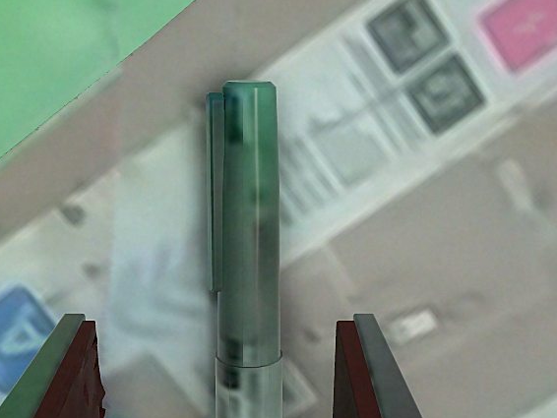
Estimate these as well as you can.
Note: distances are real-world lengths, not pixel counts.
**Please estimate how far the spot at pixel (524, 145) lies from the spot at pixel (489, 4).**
30 mm

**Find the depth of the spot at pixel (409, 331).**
165 mm

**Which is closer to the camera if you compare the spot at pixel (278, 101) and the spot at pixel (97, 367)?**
the spot at pixel (97, 367)

